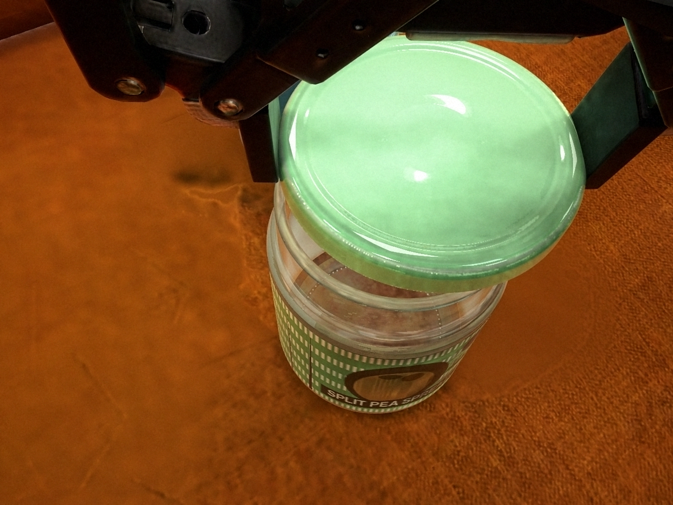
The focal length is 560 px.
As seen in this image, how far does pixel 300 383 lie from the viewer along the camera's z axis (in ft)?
0.83

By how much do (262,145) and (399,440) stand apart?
0.521 feet

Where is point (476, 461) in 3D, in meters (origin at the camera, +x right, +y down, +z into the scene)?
(0.060, 0.089, 0.240)

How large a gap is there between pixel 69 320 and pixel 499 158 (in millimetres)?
213

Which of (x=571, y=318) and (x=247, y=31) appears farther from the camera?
(x=571, y=318)

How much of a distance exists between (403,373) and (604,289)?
146 mm

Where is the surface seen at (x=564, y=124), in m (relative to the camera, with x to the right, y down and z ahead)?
(0.064, -0.036, 0.157)

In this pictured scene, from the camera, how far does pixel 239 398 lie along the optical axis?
24.9 centimetres

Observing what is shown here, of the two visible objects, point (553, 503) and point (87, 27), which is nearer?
point (87, 27)

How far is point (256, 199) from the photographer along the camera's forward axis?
0.995 feet

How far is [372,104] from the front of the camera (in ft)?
0.52

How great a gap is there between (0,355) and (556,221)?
0.24 meters

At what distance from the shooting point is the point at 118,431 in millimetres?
241

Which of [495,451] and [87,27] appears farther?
[495,451]

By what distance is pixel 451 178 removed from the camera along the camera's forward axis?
0.483ft

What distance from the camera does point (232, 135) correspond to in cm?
32.6

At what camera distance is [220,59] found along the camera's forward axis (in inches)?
4.28

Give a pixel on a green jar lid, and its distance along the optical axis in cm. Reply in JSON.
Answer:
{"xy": [490, 151], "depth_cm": 15.2}
